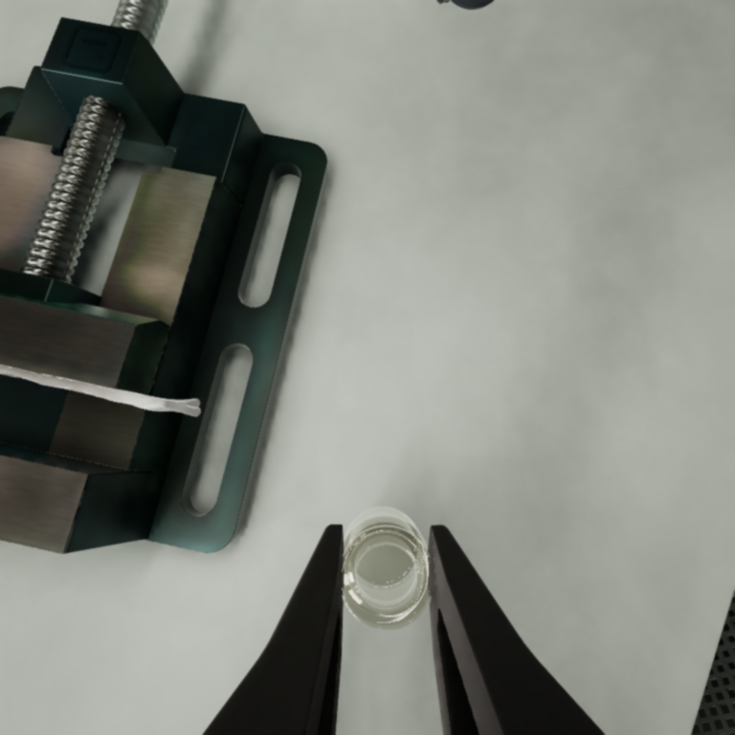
What's the approach-axis offset to the white padding strip near (x=145, y=401) from the fingertips? 2.6 cm.
Which direction and how far sideways to align the fingertips with the white padding strip near (x=145, y=401)? Left by 5.8 cm.
Am I supposed to move up or down in my camera frame to point at the white padding strip near (x=145, y=401)? Up.
